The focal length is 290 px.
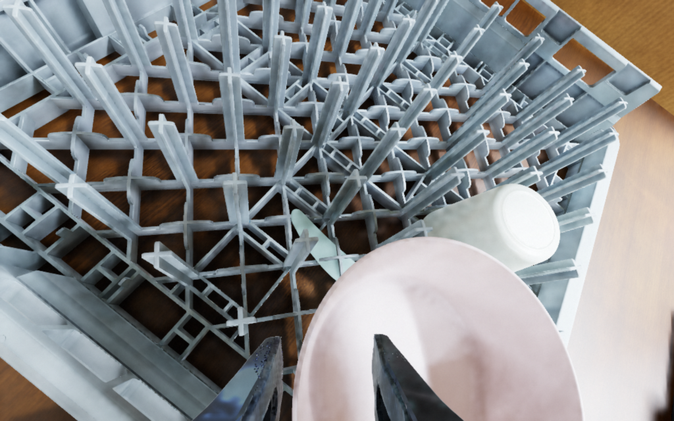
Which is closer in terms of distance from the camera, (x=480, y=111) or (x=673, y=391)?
(x=480, y=111)

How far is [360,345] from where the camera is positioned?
0.491ft

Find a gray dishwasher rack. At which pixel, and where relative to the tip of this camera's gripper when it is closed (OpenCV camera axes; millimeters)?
[61,353], offset (-109, 14, 30)

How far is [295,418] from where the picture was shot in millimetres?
93

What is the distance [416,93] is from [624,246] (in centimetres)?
32.0

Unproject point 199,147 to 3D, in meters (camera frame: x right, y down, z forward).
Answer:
(-0.119, -0.054, 0.254)

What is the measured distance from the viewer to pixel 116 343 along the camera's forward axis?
0.16 m

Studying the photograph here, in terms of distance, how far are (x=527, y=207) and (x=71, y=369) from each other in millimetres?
260

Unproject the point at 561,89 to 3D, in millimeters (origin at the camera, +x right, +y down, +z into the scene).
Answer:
(241, -129, 315)

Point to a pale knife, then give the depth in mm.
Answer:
(297, 218), 237 mm

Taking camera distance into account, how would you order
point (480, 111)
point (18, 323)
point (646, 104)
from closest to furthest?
point (18, 323)
point (480, 111)
point (646, 104)

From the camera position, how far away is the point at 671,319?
34.2cm

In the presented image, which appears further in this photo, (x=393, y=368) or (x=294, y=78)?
(x=294, y=78)

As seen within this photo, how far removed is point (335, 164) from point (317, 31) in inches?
4.45

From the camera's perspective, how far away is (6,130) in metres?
0.15

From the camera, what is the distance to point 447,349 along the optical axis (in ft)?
0.53

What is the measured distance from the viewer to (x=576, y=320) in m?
0.31

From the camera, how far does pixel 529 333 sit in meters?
0.14

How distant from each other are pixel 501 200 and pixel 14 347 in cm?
25.8
